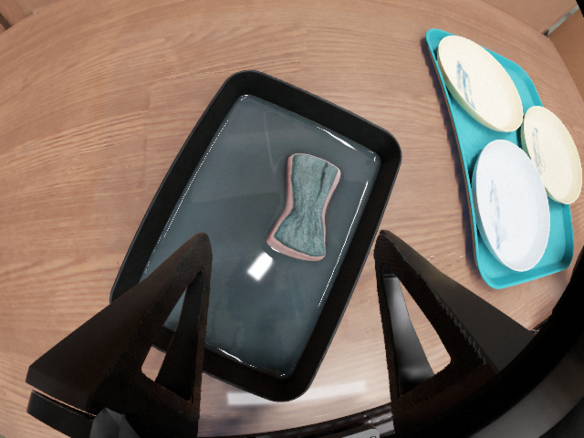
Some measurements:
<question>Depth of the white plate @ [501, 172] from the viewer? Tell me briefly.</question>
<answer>Approximately 30.4 cm.</answer>
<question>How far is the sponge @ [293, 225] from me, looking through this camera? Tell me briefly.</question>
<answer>It's 23.8 cm away.</answer>
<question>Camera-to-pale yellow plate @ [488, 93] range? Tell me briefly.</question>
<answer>It's 32.8 cm away.</answer>
